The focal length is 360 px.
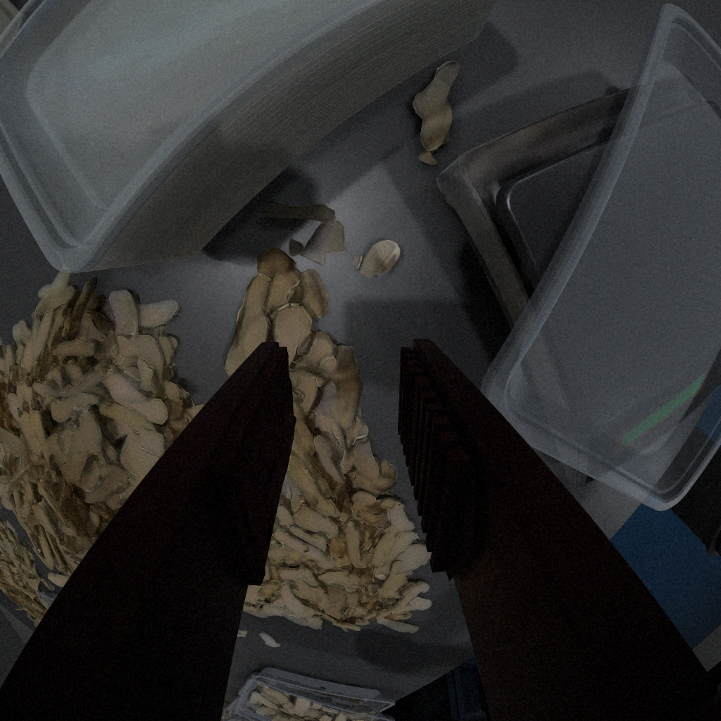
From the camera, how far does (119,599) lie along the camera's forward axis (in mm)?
17

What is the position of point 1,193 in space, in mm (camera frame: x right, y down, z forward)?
(-361, -168, 202)

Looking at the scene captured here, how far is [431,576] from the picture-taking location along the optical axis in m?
0.309

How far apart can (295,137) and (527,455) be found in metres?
0.163

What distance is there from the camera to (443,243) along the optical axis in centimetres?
21.6

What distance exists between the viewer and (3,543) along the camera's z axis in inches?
13.75

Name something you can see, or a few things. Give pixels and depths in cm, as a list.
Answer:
- mushroom slice [437, 104]: 18.2 cm

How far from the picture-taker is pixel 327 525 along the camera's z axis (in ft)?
0.896

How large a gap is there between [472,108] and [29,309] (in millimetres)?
410

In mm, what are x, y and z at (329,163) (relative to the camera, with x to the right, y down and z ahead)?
(-19, -124, 202)

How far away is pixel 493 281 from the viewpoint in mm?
192

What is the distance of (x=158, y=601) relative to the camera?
0.78 inches

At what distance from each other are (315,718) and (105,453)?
52.7 cm

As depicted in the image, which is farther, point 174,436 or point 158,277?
point 174,436

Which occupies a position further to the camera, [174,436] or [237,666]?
[237,666]

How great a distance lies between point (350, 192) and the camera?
0.682 ft

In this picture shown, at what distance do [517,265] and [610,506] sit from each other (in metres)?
0.291

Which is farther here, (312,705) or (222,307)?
(312,705)
